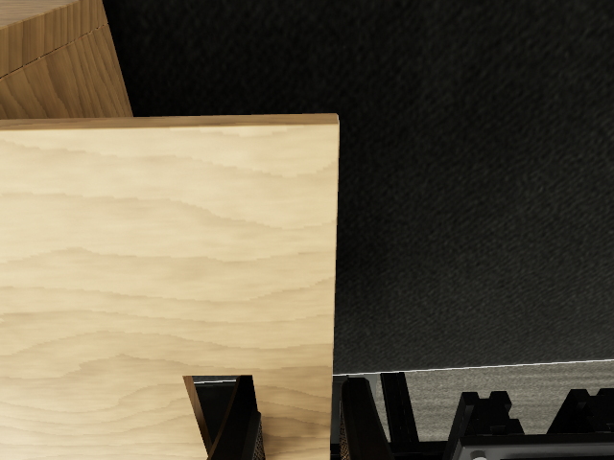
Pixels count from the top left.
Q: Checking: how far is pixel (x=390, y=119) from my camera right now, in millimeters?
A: About 146 millimeters.
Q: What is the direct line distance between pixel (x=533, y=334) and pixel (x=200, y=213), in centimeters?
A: About 20.8 centimeters.
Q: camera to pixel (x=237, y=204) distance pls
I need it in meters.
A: About 0.060 meters.
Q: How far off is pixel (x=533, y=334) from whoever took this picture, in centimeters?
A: About 21.3 centimeters.
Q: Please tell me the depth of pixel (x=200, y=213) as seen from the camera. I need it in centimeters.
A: About 6.1 centimeters.
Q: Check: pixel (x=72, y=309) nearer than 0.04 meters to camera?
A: No.
